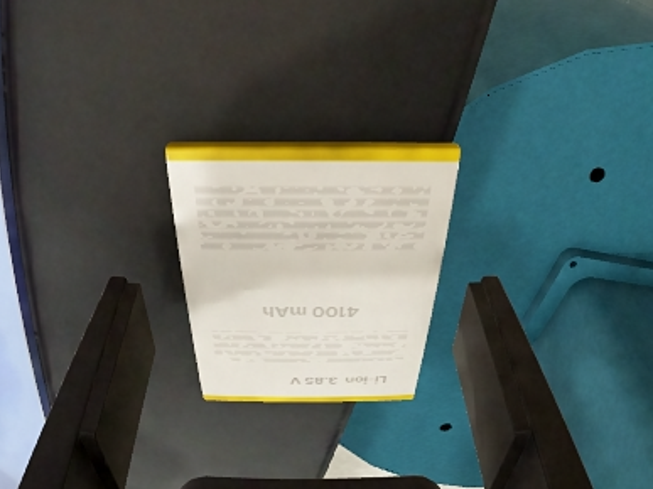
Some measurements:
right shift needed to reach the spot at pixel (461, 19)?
Yes
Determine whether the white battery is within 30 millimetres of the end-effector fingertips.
Yes
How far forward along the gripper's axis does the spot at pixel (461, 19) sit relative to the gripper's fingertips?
14 millimetres
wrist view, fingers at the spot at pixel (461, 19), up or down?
Up
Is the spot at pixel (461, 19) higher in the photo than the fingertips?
Yes
